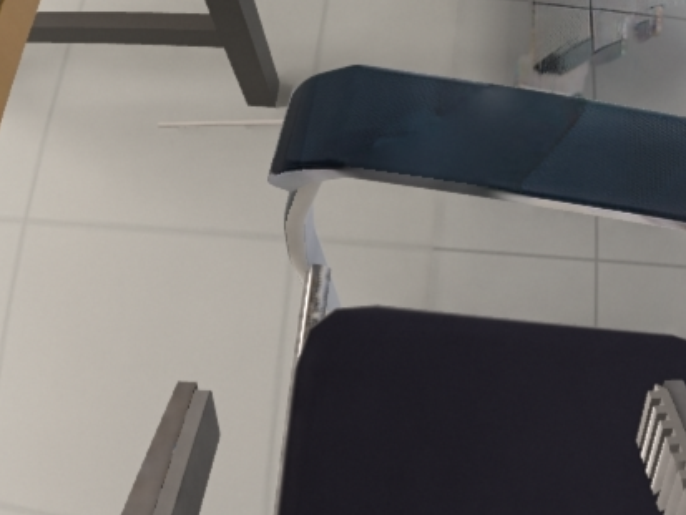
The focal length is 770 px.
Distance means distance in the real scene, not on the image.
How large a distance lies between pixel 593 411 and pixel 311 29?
0.783 meters

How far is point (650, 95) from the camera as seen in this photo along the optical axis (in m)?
1.020

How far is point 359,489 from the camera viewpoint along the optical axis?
467 mm

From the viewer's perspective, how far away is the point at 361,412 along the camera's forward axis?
1.575ft

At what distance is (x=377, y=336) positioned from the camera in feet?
1.617

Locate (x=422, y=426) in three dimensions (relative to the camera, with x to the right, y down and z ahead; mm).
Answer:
(50, 106, 475)

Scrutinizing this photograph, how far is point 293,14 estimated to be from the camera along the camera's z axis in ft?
3.600

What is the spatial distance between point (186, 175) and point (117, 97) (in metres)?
0.176

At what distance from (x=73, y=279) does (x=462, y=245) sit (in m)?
0.525

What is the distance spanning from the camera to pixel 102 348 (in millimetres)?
981

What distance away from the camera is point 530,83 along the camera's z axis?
1.038m

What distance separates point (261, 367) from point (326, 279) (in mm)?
418

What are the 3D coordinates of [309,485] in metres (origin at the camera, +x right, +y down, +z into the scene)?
(-0.022, 0.144, 0.470)

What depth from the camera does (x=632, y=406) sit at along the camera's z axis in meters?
0.466

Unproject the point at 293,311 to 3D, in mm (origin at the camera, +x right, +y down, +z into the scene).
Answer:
(-63, 68, 973)

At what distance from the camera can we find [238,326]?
97.4 centimetres
